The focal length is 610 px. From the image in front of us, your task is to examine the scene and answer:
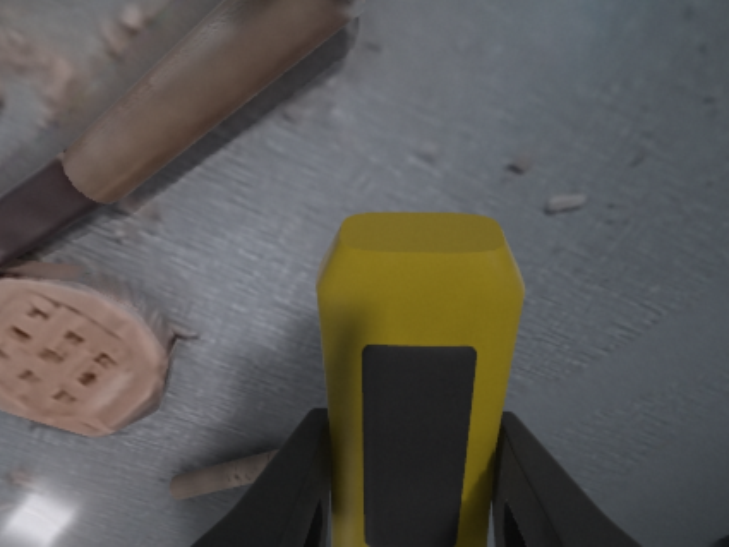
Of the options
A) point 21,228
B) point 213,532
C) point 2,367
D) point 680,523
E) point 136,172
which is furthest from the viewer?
point 680,523

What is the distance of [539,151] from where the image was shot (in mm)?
226

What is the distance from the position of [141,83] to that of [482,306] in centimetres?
16.4

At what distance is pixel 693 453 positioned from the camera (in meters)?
0.30

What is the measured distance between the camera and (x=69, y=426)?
291 mm

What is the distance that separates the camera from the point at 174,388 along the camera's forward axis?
29.5 cm

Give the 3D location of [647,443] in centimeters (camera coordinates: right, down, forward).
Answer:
(14.0, 8.4, 29.9)

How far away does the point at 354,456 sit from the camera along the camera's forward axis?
0.10 m

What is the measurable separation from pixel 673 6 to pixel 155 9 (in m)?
0.17

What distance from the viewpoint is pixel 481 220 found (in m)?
0.09

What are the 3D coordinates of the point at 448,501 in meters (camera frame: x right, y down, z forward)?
(0.014, 0.037, 0.099)

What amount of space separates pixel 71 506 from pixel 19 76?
23.4 centimetres

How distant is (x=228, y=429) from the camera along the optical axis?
12.09 inches

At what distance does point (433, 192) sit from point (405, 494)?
0.15 metres

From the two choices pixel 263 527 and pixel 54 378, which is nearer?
pixel 263 527

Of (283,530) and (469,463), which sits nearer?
(283,530)

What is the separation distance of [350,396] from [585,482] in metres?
0.27

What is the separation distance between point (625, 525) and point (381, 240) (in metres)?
0.32

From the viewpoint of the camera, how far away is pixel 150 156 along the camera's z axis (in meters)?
0.21

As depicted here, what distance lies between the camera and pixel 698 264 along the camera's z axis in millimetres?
247

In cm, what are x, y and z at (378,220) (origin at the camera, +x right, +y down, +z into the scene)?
(0.2, -0.7, 8.6)

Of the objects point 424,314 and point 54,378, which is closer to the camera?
point 424,314

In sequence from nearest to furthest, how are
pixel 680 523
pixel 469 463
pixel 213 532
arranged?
1. pixel 213 532
2. pixel 469 463
3. pixel 680 523
